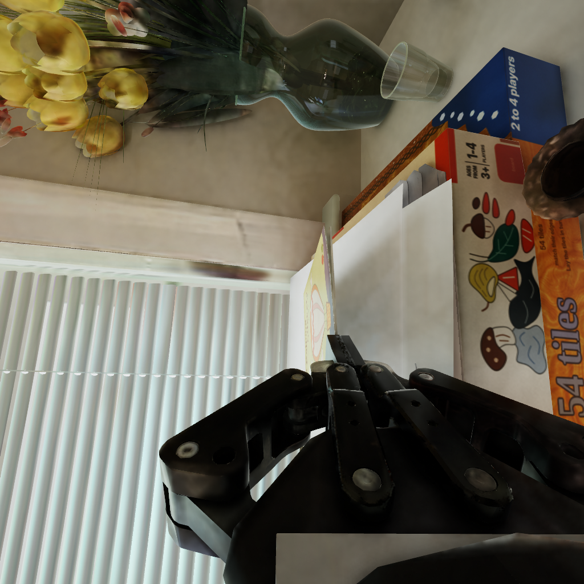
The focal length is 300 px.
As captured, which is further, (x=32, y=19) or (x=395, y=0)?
(x=395, y=0)

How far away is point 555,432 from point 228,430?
0.308 feet

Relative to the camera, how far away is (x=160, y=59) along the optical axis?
41.8 centimetres

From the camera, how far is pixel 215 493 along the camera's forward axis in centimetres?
7.3

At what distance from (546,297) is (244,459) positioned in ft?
0.648

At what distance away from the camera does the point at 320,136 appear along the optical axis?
0.527 m

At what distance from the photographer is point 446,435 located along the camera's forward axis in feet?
0.260

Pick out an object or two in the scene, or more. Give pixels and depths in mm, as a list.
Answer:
- small glass [409,63]: 304 mm
- sticker book [315,345]: 237 mm

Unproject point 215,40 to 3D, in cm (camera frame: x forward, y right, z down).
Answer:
(38.5, -9.8, -32.1)

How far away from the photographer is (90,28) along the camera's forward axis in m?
0.361

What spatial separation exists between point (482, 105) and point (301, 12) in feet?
1.322

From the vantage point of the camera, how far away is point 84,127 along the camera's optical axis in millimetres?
397

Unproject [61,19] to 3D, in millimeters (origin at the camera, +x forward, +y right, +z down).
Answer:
(222, -170, -201)

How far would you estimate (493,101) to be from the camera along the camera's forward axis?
8.25 inches

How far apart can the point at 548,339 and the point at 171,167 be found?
1.581 feet

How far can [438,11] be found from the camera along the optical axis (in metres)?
0.362

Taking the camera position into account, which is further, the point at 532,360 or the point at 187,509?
the point at 532,360

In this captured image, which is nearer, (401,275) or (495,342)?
(495,342)
